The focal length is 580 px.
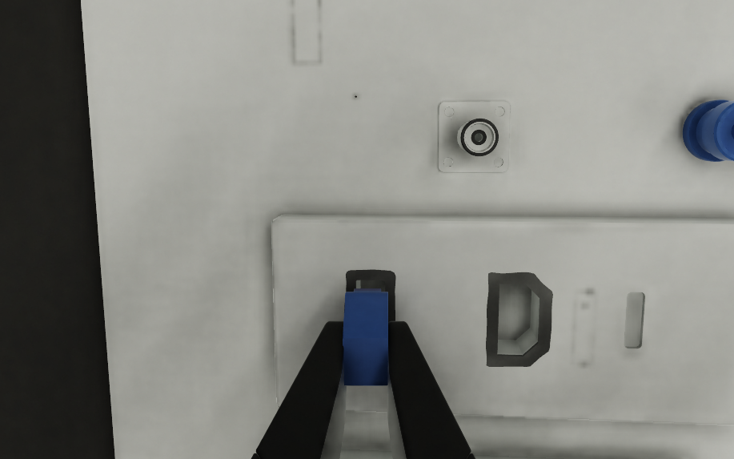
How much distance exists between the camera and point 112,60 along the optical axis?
15.0 centimetres

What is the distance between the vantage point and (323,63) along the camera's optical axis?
0.476 feet

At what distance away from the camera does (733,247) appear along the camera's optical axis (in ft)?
0.44

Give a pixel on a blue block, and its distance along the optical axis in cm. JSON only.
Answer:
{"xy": [370, 347], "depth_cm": 11.5}

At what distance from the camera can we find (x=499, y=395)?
0.477 feet

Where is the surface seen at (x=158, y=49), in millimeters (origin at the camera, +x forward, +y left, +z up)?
(149, 54, 46)

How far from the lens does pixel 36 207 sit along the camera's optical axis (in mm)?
168

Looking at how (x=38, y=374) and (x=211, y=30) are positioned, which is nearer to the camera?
(x=211, y=30)

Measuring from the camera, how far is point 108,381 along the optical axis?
17.4 cm

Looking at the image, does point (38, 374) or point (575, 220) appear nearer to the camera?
point (575, 220)

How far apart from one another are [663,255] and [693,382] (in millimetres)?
33

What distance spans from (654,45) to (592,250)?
51mm

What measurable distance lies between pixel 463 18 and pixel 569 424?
4.29 inches

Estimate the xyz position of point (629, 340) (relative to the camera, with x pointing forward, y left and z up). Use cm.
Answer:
(14.1, -6.5, -2.7)

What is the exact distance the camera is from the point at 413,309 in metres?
0.14

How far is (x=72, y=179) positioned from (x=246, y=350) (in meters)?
0.07

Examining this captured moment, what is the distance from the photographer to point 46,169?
6.52 inches
